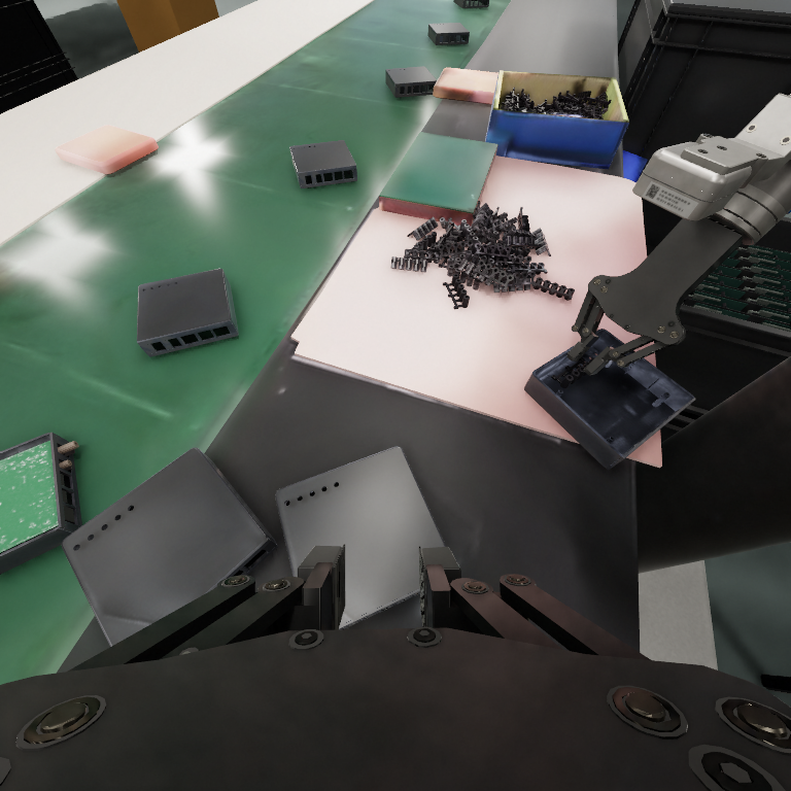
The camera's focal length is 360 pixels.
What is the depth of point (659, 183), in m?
0.203
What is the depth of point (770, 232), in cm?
86.7
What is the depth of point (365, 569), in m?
0.259
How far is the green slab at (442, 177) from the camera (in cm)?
57.1
